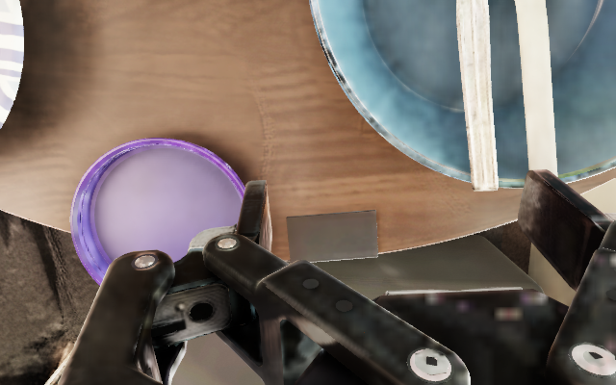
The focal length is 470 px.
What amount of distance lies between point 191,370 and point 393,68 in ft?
3.200

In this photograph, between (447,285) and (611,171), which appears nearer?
(611,171)

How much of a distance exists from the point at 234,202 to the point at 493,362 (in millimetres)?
188

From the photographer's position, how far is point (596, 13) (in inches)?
9.01

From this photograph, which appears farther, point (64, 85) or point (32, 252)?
point (32, 252)

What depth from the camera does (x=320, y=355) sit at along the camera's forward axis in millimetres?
83

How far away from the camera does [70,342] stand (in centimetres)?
147.6

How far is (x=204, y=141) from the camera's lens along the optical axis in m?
0.245

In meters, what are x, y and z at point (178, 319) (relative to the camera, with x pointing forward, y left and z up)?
(0.108, 0.030, -0.029)

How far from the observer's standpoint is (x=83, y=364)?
0.258 feet

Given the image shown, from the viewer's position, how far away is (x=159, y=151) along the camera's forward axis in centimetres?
24.3

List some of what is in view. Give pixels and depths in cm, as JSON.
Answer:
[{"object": "beige spoon", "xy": [527, 37], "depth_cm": 19.5}, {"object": "beige fork", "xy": [472, 12], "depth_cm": 19.4}]

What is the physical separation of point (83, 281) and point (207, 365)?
615mm

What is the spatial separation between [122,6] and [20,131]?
8.4 centimetres

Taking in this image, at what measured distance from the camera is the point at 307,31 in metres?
0.233

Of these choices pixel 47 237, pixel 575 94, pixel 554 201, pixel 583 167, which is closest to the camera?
pixel 554 201

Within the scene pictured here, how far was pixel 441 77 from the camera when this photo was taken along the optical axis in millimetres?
235

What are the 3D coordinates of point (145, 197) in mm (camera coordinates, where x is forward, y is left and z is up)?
(249, 87, -3)
